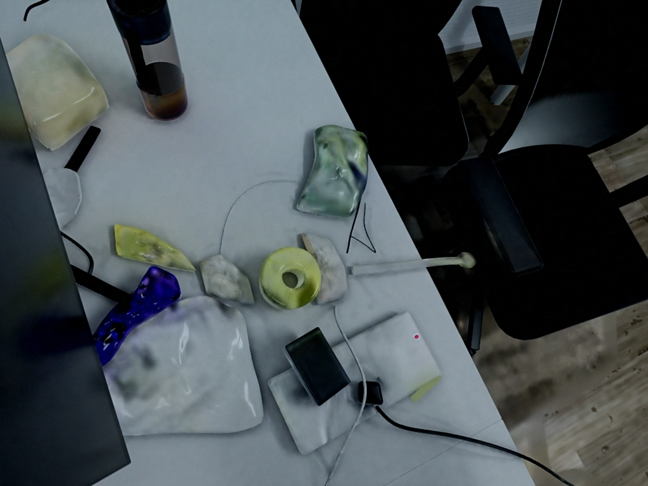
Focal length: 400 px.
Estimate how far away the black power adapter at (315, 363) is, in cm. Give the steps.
True size ≈ 8.0 cm
Edge pixels: (299, 337), (334, 394)
Size in the image = √((334 − 299)² + (394 − 337)²) = 67 px
Distance from the camera = focal length × true size / size in the image = 400 × 8.0 / 67 = 47.8 cm
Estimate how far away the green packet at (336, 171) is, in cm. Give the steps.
True size ≈ 9.0 cm
Edge pixels: (312, 166), (367, 179)
Size in the image = √((367 − 312)² + (179 − 166)²) = 57 px
Distance from the camera = focal length × true size / size in the image = 400 × 9.0 / 57 = 63.2 cm
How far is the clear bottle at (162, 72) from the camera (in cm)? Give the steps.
True size ≈ 6.6 cm
Edge pixels: (136, 78), (182, 68)
Size in the image = √((182 − 136)² + (78 − 68)²) = 47 px
Distance from the camera = focal length × true size / size in the image = 400 × 6.6 / 47 = 56.2 cm
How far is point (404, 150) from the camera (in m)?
1.080
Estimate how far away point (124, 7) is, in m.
0.473
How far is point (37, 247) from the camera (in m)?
0.386
